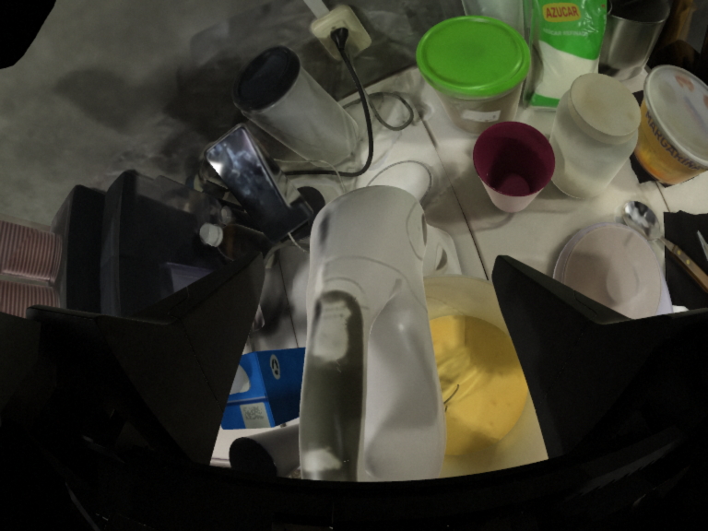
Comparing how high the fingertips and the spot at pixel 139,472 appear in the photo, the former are higher.
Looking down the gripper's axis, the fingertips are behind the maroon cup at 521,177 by 0.28 meters.
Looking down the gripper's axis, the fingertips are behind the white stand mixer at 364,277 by 0.05 meters.
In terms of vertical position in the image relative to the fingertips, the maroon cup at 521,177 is further up.
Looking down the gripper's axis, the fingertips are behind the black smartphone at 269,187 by 0.32 meters.
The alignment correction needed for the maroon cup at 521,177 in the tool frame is 0.21 meters to the right and 0.03 meters down.
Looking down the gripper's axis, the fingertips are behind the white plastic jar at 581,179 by 0.20 meters.
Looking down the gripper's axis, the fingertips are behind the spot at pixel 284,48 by 0.32 meters.
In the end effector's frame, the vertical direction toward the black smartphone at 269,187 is down.
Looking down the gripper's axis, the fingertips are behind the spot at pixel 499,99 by 0.26 meters.
